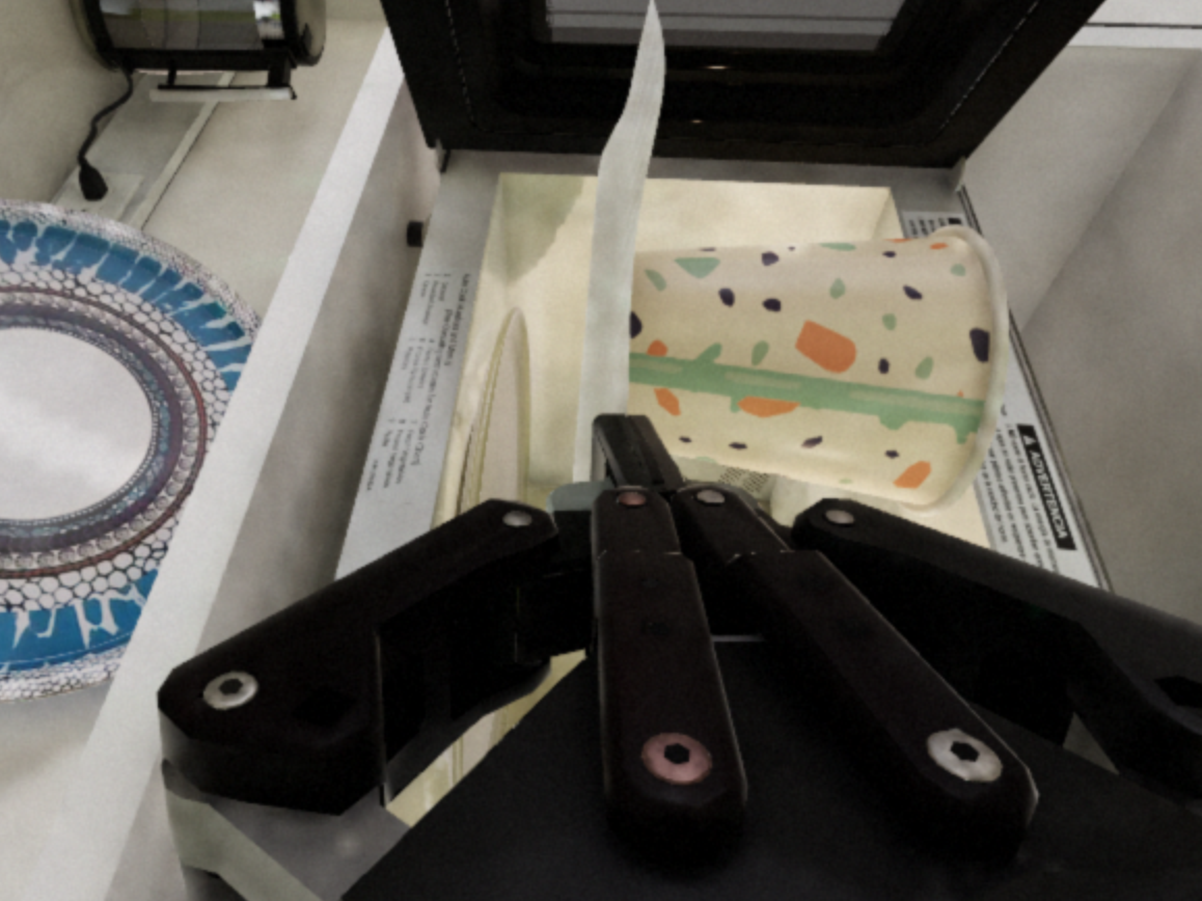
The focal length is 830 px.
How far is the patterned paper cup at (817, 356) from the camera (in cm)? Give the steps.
Physical size ~ 7.3 cm
Edges: (817, 243), (817, 483)
Size in the image = 483 - 243 = 240 px
Distance = focal length * physical size / size in the image = 830 * 7.3 / 240 = 25.2 cm
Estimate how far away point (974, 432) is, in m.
0.23
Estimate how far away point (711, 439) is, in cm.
24.8
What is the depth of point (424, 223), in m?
0.42
